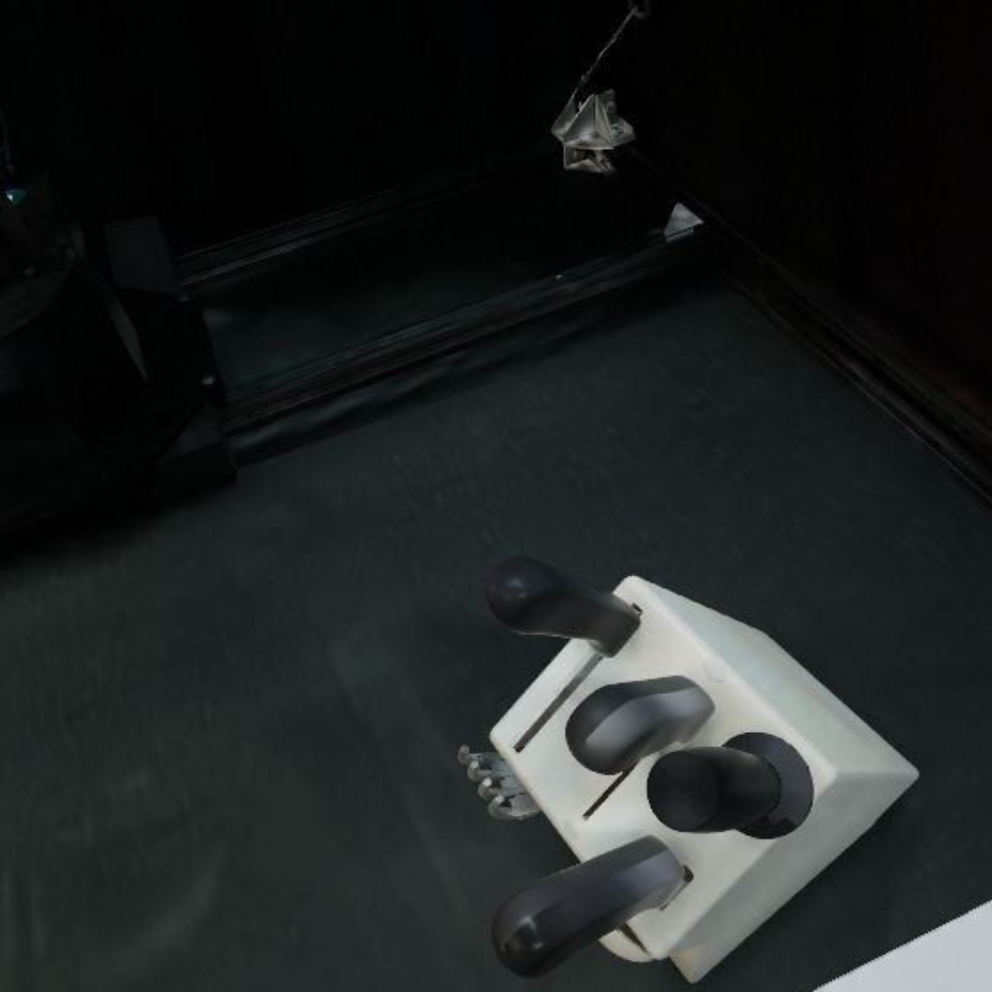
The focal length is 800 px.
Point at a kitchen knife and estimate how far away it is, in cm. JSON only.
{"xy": [639, 733], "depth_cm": 15.4}
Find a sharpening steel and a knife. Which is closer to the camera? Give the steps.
Sharpening steel: pixel (754, 781), depth: about 15.6 cm
Knife: pixel (653, 868), depth: about 18.1 cm
Compare the depths: 15.6 < 18.1
Answer: sharpening steel
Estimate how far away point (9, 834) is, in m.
0.335
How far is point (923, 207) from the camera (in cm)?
38.0
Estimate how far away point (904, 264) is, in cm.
40.5
